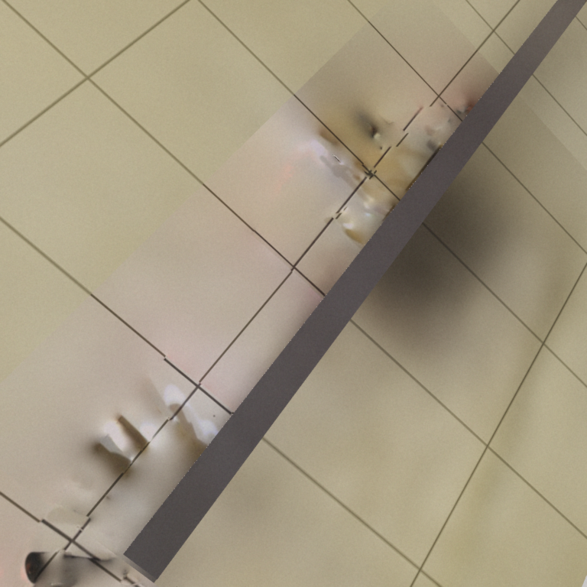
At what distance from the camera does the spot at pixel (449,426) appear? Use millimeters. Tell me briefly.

Approximately 1128 millimetres.

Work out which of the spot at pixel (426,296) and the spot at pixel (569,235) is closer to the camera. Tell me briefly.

Closer: the spot at pixel (426,296)

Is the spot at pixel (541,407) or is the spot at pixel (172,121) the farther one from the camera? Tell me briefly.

Farther: the spot at pixel (541,407)

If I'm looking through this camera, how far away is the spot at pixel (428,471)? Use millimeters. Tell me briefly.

Maybe 1091 millimetres.

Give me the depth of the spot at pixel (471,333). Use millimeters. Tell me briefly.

Depth: 1193 millimetres.

